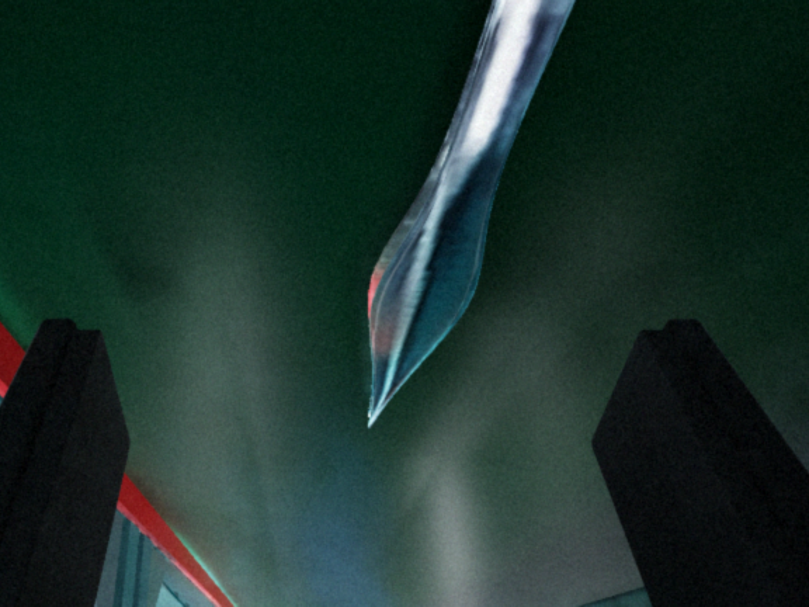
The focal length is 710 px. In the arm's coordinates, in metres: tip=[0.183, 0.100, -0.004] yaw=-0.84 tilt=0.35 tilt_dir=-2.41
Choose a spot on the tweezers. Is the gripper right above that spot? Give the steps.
Tweezers: pixel (440, 287)
Going straight down, the gripper lands at: (359, 264)
Gap right in the picture ≈ 0.010 m
Gap up in the picture ≈ 0.003 m
Picture right, in the arm's axes = (cos(yaw), sin(yaw)) = (cos(-0.84), sin(-0.84)) = (0.667, -0.745)
Picture up, in the arm's axes = (-sin(yaw), cos(yaw)) = (0.745, 0.667)
Move = gap right · picture right + gap up · picture up = 0.010 · (0.667, -0.745) + 0.003 · (0.745, 0.667) = (0.009, -0.005) m
Target = tip + move = (0.183, 0.100) + (0.009, -0.005) = (0.192, 0.095) m
Distance to move = √(0.009² + (-0.005)²) = 0.010 m
Lined up (within 0.02 m)? 0.010 < 0.02, so yes
